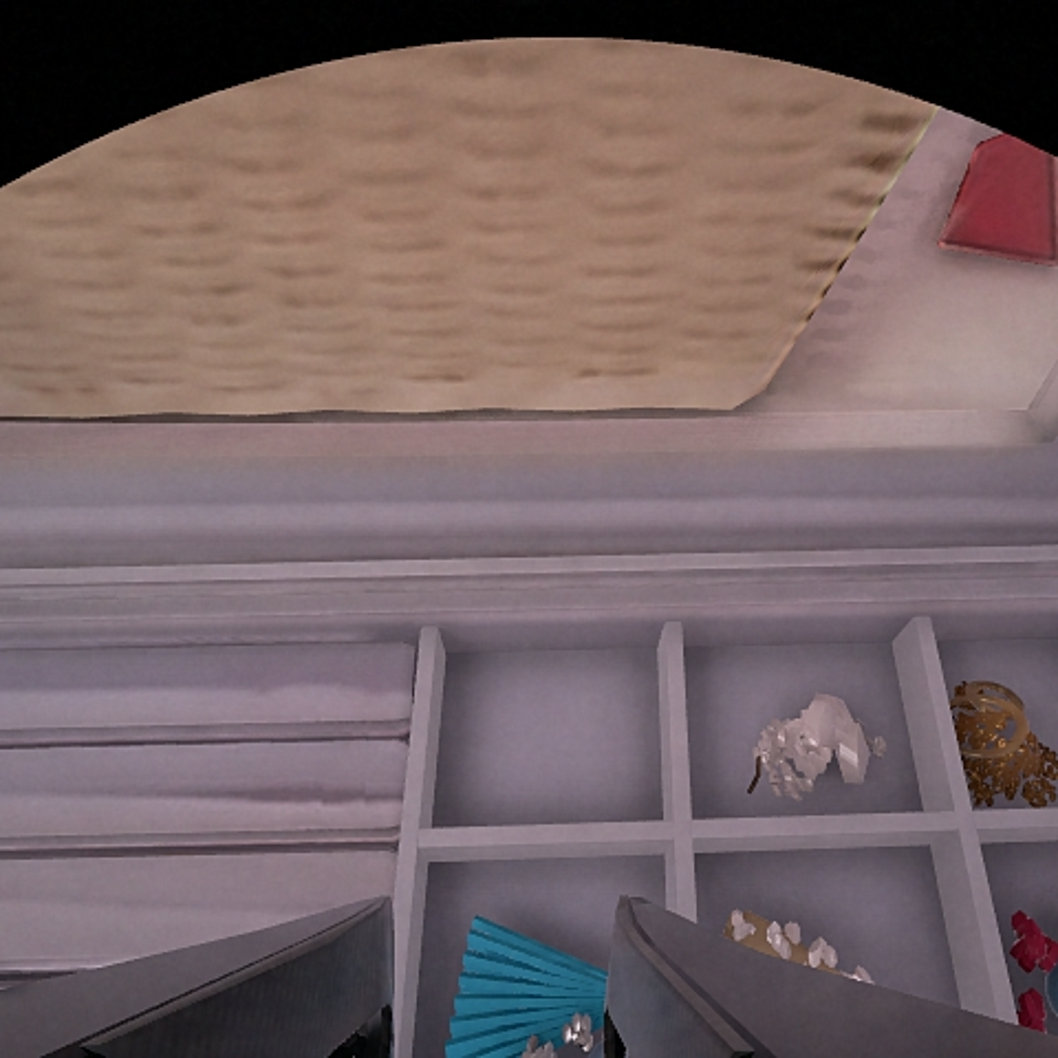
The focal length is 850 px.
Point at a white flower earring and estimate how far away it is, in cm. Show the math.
Location: (825, 717)
Edges: (774, 795), (850, 715)
Apparent span = sqrt((850 - 774)^2 + (795 - 715)^2) = 110 px
Actual span: about 2.4 cm
Distance from the camera = focal length * actual span / apparent span = 850 * 2.4 / 110 = 18.5 cm
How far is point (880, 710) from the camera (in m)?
0.19
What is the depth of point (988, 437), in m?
0.17
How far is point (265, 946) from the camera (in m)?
0.06
